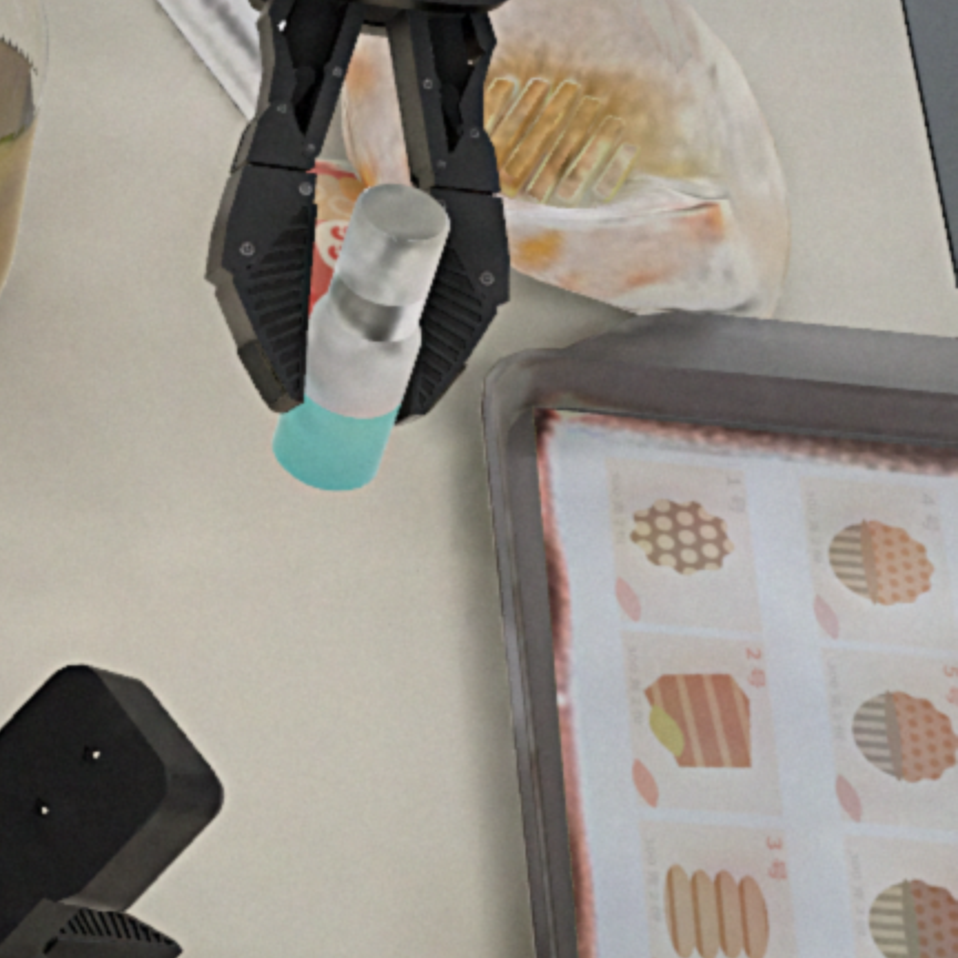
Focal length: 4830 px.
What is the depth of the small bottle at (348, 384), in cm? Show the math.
Actual size ≈ 3.2 cm
Edge pixels: (306, 371), (401, 401)
Size in the image = sqrt((401 - 306)^2 + (401 - 371)^2) = 100 px
Depth = focal length * actual size / size in the image = 4830 * 3.2 / 100 = 154.6 cm
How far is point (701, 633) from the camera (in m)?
1.709
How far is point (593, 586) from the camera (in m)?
1.714
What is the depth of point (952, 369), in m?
1.797
